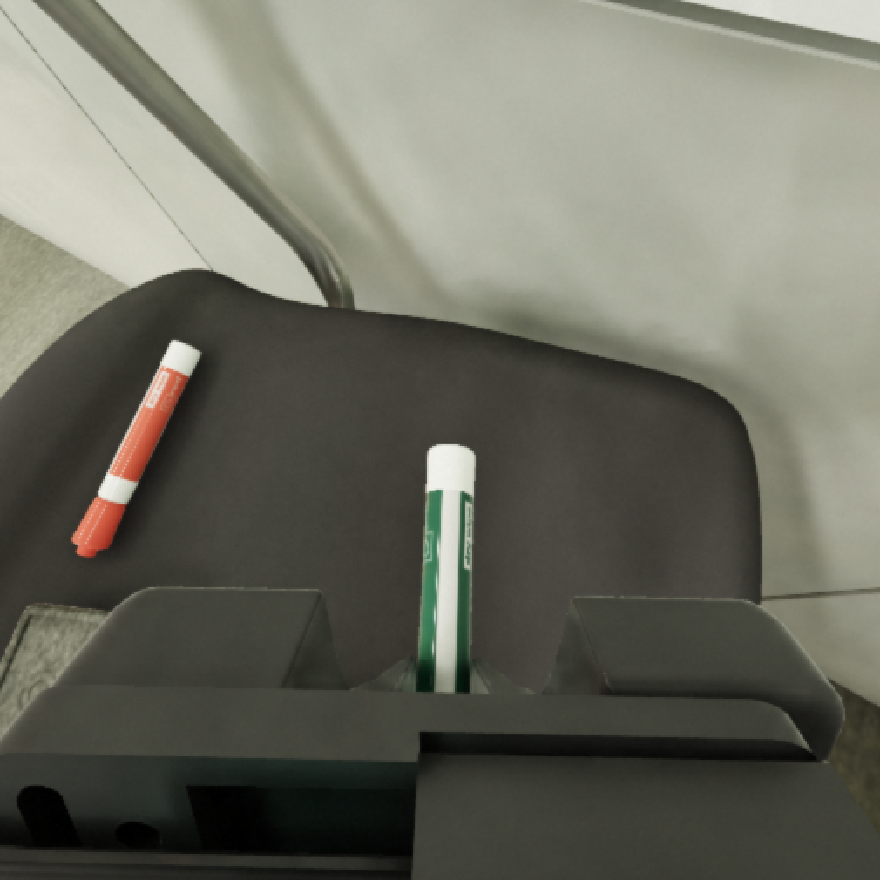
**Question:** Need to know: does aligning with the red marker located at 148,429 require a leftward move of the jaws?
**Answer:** yes

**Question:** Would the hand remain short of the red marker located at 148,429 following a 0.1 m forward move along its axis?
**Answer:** yes

